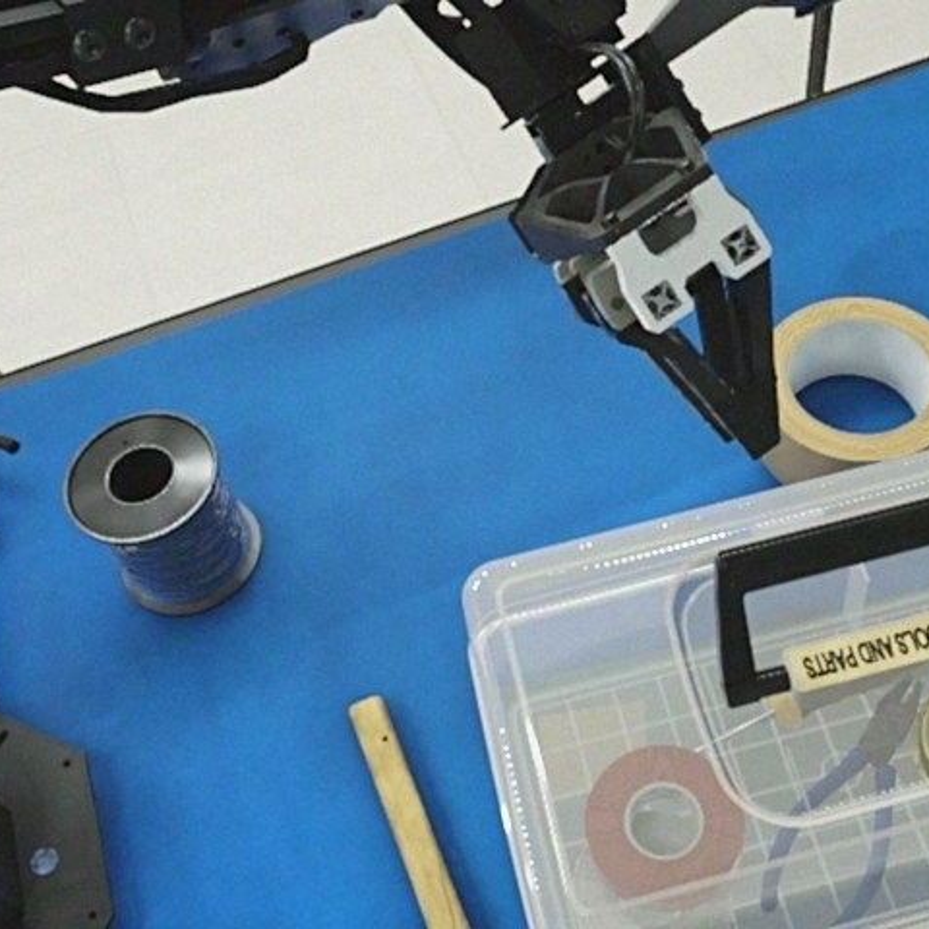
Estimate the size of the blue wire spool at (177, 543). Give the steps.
Physical size ≈ 11.5 cm
Edge pixels: (111, 423), (213, 609)
Apparent size = √((213 - 111)² + (609 - 423)²) = 212 px
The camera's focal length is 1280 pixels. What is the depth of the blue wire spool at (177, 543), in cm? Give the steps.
Distance from the camera = focal length · physical size / apparent size = 1280 · 11.5 / 212 = 69.4 cm
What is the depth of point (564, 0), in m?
0.432
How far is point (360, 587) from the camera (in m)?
0.709
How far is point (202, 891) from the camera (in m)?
0.624
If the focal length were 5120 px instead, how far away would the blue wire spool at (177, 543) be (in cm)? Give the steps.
Distance from the camera = focal length · physical size / apparent size = 5120 · 11.5 / 212 = 277.7 cm
